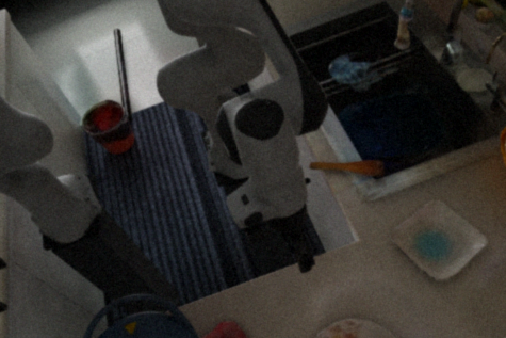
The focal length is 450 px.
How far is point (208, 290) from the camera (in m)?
1.985
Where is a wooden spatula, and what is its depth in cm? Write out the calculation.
Pixel: (365, 171)
Endpoints: (308, 167), (383, 167)
Size in pixels = 383 - 308 = 75 px
Physical size ~ 19.5 cm
Distance from the camera = focal length * physical size / size in pixels = 450 * 19.5 / 75 = 117.0 cm
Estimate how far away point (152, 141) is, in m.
2.533
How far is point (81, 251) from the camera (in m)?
1.305
